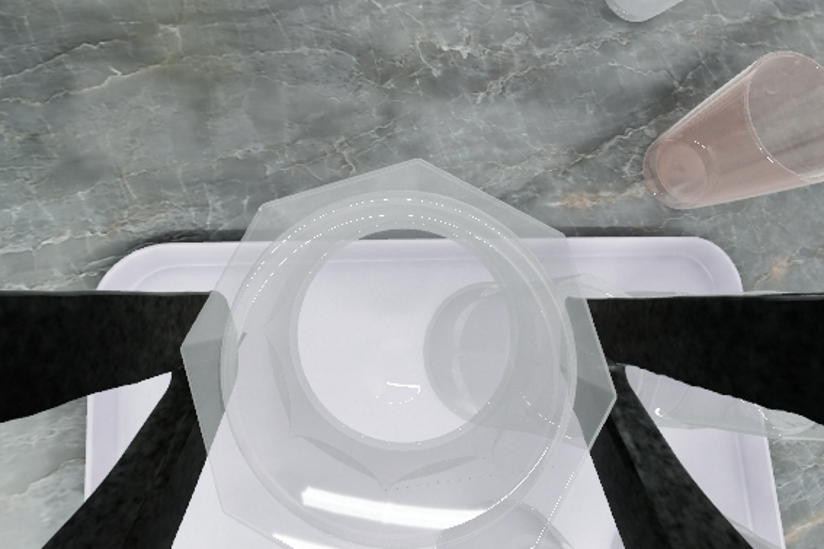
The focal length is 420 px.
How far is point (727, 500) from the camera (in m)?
0.266
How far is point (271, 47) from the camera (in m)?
0.248
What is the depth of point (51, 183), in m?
0.214
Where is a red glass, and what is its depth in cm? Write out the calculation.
Pixel: (720, 154)
Edge pixels: (733, 78), (759, 195)
Span in pixels = √((759 - 733)² + (195 - 78)²) = 120 px
Real span ≈ 6.6 cm
Depth = focal length × real span / span in pixels = 420 × 6.6 / 120 = 23.1 cm
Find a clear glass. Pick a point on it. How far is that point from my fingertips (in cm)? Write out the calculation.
Where the fingertips would meet: at (397, 337), depth ≈ 8.9 cm
Clear glass: at (382, 458), depth ≈ 6.5 cm
Ahead = object depth - fingertip depth = 6.5 - 8.9 = -2.4 cm
Right of the fingertips ≈ -0.2 cm
Down from the fingertips ≈ 1.6 cm
Total distance = √(ahead² + right² + down²) = √((-2.4)² + (-0.2)² + 1.6²) = 2.9 cm
